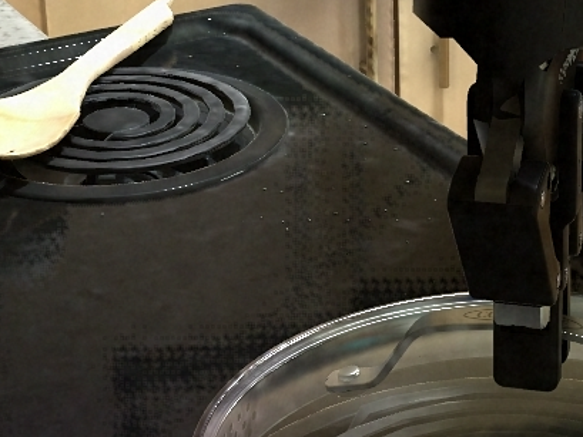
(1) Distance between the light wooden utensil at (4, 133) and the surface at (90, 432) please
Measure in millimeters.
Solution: 291
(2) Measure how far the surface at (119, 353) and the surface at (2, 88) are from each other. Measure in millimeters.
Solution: 337
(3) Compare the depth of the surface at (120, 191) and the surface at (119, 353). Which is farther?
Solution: surface at (120, 191)
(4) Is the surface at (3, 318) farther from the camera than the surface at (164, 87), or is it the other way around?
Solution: surface at (164, 87)
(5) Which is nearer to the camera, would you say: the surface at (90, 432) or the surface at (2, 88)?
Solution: surface at (90, 432)
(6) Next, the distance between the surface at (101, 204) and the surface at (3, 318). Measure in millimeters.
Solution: 124
